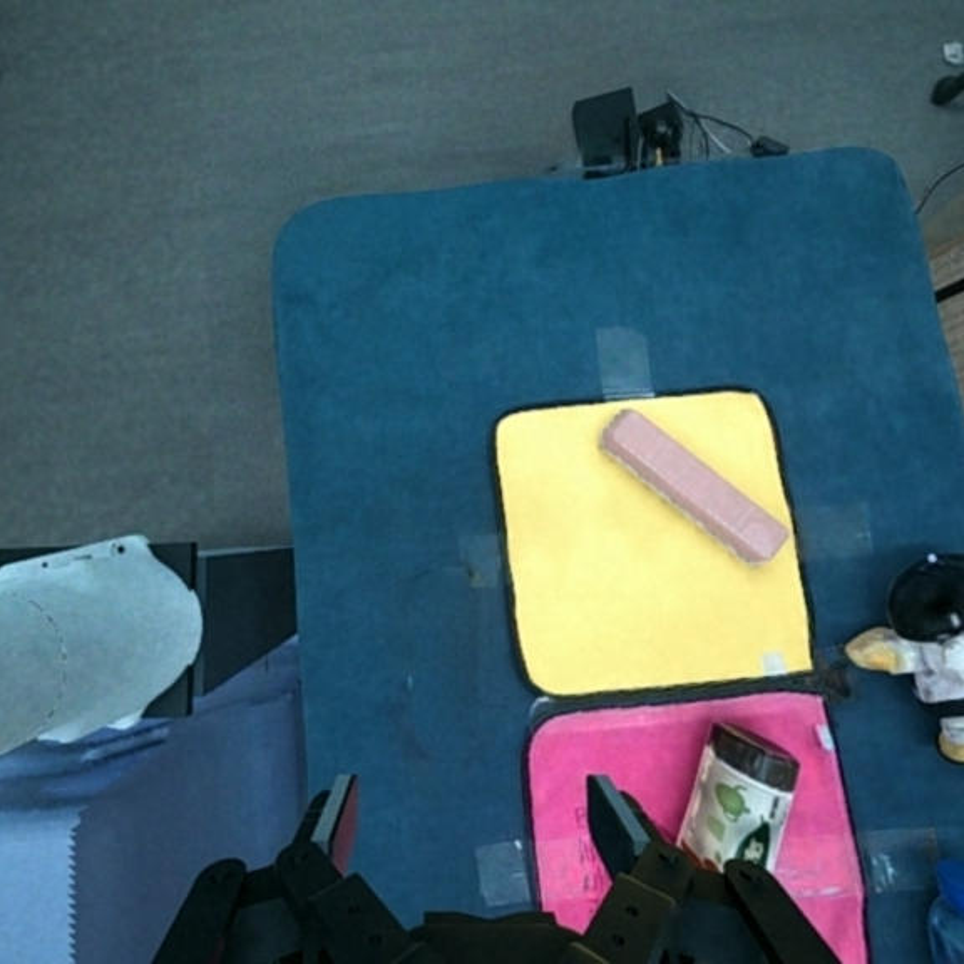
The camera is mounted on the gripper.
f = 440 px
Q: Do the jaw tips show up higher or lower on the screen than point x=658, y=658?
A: lower
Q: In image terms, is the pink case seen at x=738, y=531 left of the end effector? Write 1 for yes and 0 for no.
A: 0
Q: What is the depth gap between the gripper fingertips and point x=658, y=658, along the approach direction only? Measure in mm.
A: 265mm
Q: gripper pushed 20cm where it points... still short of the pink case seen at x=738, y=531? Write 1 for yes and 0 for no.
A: 1
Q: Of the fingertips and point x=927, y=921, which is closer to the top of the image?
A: the fingertips
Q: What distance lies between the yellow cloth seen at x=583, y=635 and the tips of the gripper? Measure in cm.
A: 29.7cm
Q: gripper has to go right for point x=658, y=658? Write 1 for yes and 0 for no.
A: 1
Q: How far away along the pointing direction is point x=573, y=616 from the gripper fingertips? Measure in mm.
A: 268mm
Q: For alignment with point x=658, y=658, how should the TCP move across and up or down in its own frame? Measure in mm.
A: 201mm to the right / 29mm down
